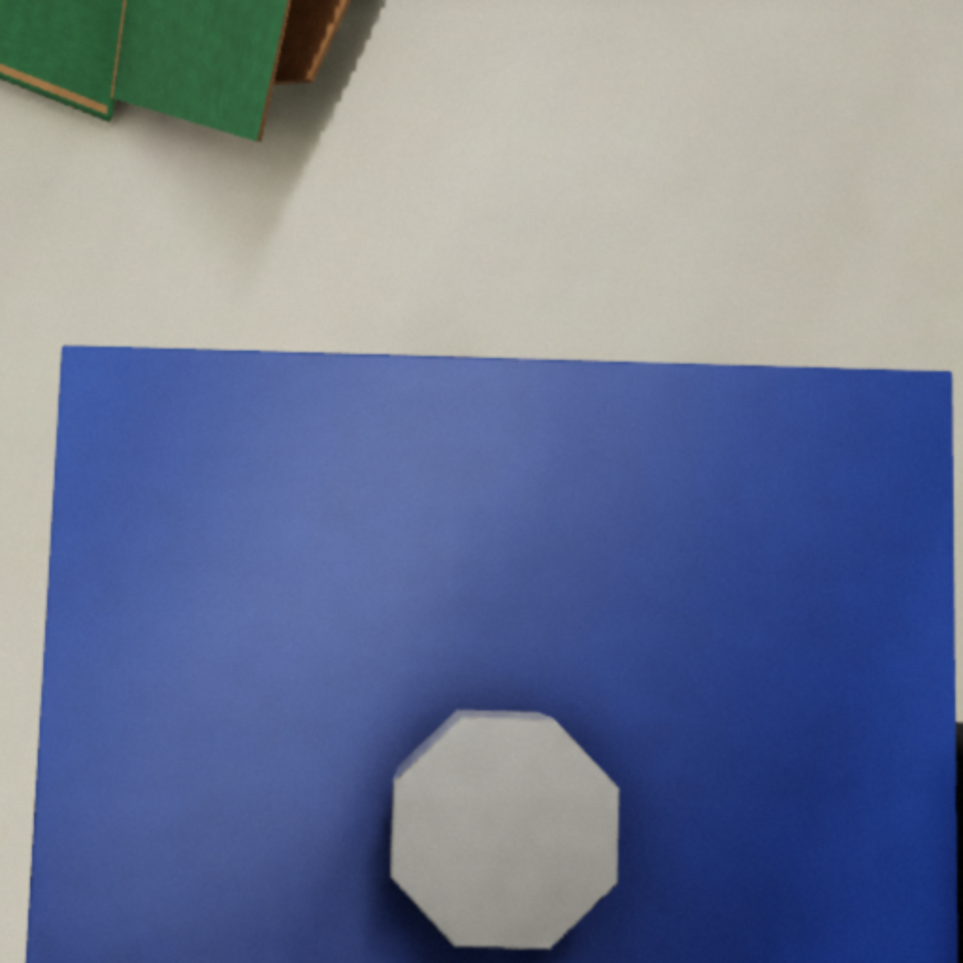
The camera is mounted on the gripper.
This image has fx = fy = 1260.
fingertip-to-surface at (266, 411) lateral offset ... Left 1.4 cm.
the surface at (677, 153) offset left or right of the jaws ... Right 6.2 cm.
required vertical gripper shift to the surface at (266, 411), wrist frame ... Up 3.8 cm.
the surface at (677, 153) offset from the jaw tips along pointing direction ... 22.1 cm.
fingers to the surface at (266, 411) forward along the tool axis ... 0.7 cm.
